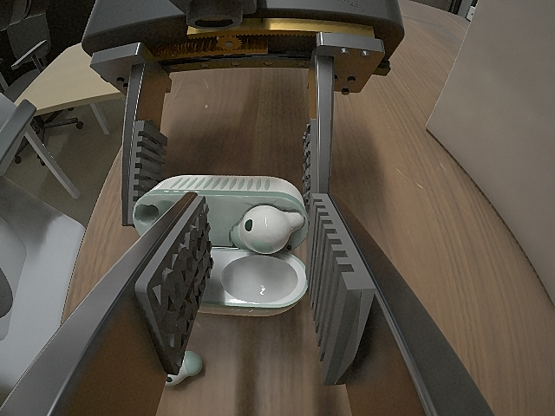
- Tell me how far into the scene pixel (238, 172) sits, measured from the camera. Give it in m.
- About 0.176 m
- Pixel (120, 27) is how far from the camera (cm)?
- About 8.2 cm
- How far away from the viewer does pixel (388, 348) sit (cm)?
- About 2.7 cm
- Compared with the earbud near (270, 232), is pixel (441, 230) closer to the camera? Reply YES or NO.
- NO
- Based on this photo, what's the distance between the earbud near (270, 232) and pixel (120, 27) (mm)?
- About 102 mm
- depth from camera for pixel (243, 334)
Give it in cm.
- About 12.2 cm
